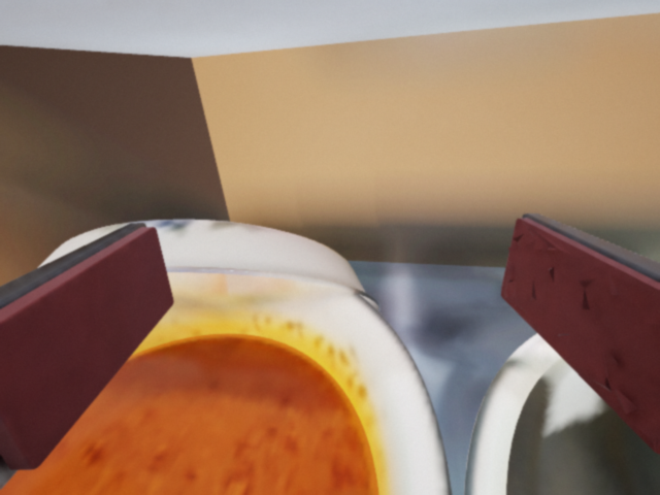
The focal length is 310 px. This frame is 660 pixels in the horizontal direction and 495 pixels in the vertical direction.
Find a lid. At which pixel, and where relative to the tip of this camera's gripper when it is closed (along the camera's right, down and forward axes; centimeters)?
[179,251], offset (-6.1, -0.2, 4.7)

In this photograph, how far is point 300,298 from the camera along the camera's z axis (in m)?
0.179

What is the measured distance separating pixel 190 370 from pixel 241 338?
0.034 meters

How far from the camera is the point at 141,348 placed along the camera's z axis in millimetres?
200

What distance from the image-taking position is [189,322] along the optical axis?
0.673 ft

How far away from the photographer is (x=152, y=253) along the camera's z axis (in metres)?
0.072

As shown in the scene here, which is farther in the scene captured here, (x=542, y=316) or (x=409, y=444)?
(x=409, y=444)

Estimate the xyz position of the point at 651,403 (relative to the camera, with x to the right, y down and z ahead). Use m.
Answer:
(0.044, 0.022, 0.043)

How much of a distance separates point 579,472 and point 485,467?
0.078ft

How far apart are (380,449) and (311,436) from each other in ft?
0.112

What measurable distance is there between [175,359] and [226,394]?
4.7cm

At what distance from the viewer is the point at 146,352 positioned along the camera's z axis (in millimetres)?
199

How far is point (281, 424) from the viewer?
5.97 inches

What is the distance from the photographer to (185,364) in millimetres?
188

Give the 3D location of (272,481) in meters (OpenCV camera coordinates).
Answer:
(-0.024, 0.097, 0.130)

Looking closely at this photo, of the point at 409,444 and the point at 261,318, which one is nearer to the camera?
the point at 409,444

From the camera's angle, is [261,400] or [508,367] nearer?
[508,367]

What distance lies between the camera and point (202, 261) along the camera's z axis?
123 millimetres
